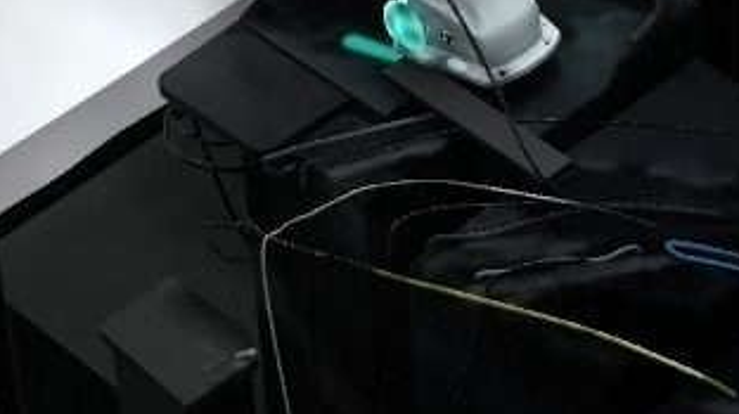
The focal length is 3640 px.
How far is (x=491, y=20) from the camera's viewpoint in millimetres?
4615

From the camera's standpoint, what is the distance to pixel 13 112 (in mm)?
4738

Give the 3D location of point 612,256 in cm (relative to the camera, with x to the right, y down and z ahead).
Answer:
(30.0, 6.1, 450.8)

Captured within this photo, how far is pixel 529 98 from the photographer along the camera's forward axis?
468.8 cm

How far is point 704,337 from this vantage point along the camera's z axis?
448.7 centimetres

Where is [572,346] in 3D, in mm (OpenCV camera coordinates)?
(245, 169, 4418)

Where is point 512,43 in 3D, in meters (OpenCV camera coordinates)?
(0.182, -0.208, 4.633)

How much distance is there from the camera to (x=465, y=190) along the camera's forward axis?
15.487 feet

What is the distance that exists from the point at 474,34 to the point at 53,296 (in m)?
1.160

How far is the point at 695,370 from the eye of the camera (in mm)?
4510

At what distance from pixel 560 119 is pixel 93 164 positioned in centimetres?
127.8

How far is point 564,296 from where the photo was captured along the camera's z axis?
447.2 cm

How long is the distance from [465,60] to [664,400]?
0.515 metres

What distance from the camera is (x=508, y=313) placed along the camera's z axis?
14.638 feet

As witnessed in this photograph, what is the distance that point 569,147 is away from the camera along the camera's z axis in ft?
15.429

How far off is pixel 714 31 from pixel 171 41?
1229 millimetres

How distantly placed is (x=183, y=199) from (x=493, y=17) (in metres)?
1.167
